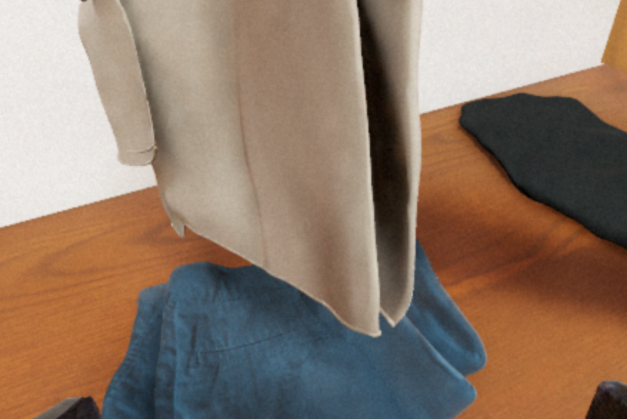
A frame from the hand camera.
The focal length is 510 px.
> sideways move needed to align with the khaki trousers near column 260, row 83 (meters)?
0.032 left
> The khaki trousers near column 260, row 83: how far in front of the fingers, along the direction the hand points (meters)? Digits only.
0.131
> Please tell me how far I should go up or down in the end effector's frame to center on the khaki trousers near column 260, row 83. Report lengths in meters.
0.041 up
